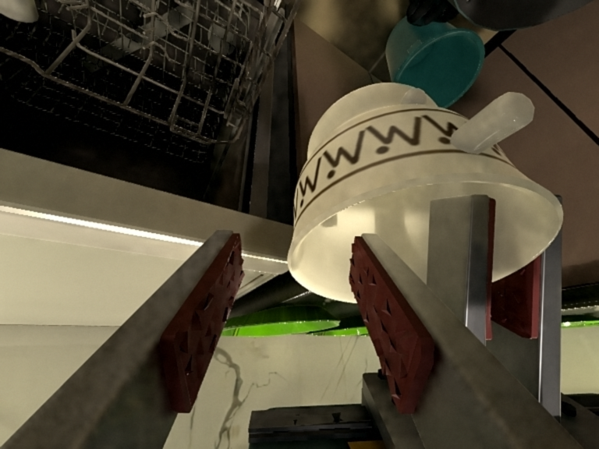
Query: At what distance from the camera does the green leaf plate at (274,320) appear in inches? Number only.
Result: 10
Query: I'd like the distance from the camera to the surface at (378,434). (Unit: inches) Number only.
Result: 3
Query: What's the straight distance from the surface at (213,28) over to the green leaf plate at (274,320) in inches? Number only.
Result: 28
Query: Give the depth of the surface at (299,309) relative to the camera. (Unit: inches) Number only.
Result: 11
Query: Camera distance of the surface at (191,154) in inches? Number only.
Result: 33
